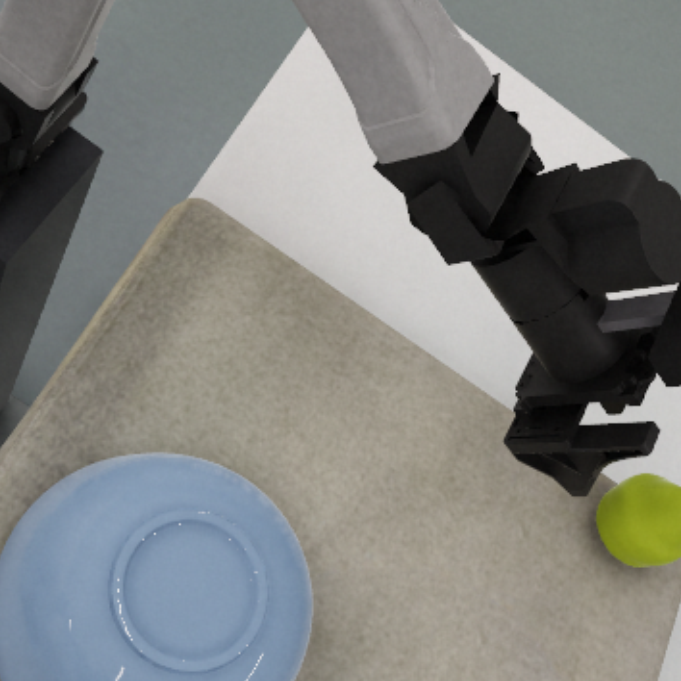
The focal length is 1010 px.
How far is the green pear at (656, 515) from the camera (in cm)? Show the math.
Actual size ≈ 6.8 cm
Edges: (639, 567), (669, 480)
Size in pixels = √((669 - 639)² + (567 - 480)²) = 92 px
Depth = focal length × actual size / size in pixels = 1010 × 6.8 / 92 = 74.7 cm
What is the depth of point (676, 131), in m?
2.220
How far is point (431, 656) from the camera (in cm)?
69.6
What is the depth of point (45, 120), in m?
0.695
